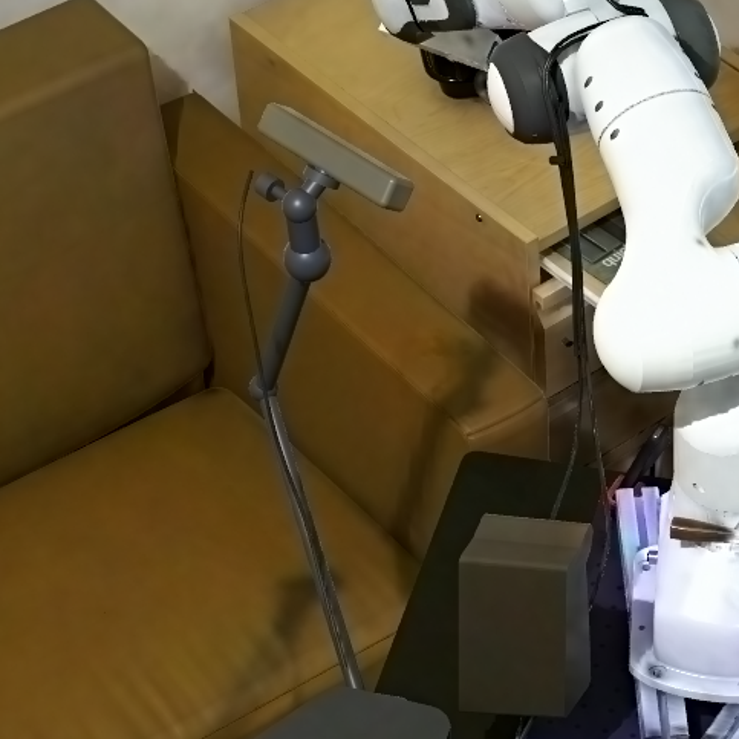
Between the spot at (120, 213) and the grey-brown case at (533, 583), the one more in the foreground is the grey-brown case at (533, 583).
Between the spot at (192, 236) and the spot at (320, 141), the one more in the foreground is the spot at (320, 141).
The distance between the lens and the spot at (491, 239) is 11.9 feet.
